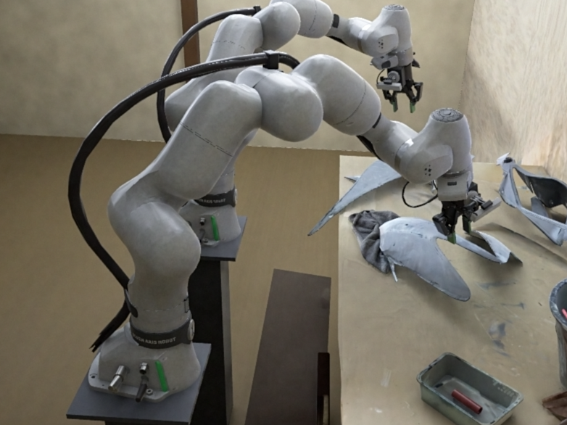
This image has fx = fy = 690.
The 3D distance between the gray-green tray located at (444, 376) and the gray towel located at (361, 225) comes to 66cm.
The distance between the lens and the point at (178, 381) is 135cm.
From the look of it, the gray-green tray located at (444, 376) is 141cm from the camera.
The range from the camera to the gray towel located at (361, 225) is 198cm.
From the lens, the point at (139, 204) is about 123cm away.
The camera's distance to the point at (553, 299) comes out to 133cm.
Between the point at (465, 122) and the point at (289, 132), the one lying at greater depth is the point at (465, 122).
